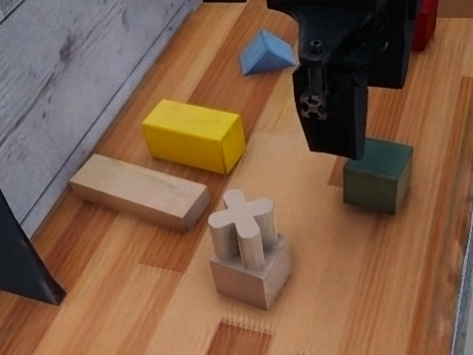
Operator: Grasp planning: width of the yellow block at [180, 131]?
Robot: 1.5 in
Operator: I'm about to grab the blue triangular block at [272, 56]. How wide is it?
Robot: 1.6 in
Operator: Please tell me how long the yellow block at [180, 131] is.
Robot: 2.7 in
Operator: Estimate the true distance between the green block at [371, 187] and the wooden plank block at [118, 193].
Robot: 5.9 in
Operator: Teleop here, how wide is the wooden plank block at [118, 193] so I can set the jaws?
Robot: 1.3 in
